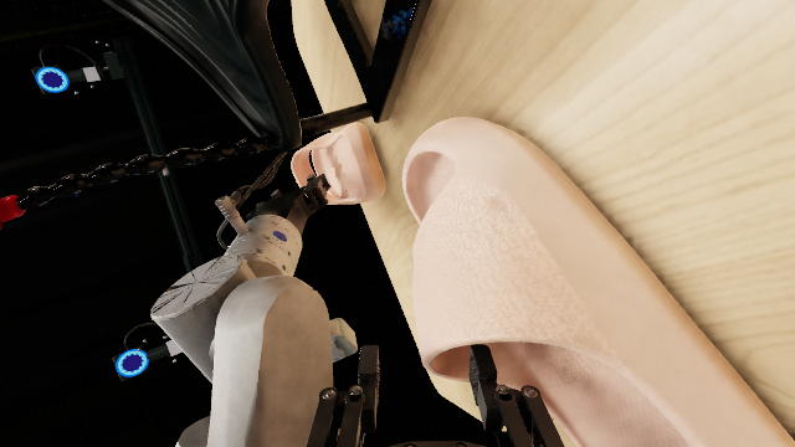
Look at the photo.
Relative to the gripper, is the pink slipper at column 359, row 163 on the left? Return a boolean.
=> true
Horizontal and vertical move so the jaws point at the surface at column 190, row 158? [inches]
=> Correction is 6.8 in to the left and 2.4 in up.
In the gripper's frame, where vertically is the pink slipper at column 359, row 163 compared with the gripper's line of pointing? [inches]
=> About 1.3 in up.
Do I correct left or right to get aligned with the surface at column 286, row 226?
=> The answer is left.
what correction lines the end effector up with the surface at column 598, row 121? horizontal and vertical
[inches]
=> Translate 2.5 in to the right and 4.2 in up.
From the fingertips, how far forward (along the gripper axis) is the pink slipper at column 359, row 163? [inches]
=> The pink slipper at column 359, row 163 is 10.5 in ahead.
